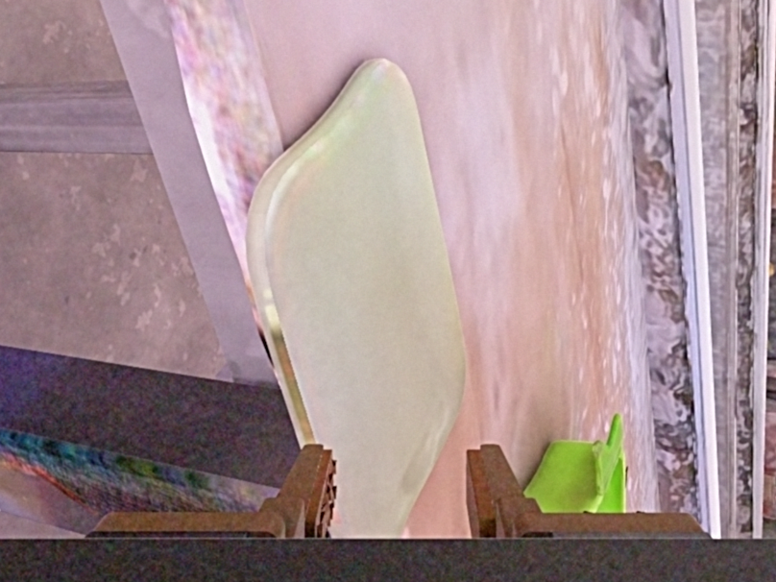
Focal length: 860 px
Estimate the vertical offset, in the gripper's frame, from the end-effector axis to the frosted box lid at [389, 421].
3 centimetres down
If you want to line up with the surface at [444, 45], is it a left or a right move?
Right
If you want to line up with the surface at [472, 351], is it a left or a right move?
Right
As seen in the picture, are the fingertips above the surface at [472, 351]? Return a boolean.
False
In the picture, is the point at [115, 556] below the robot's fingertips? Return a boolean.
True
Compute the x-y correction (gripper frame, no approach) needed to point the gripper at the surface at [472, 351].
3 centimetres right and 4 centimetres down
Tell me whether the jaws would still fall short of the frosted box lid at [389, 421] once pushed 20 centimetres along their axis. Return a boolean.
False
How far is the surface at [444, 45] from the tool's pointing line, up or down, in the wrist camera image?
11 centimetres up
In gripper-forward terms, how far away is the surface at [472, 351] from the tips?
24 centimetres
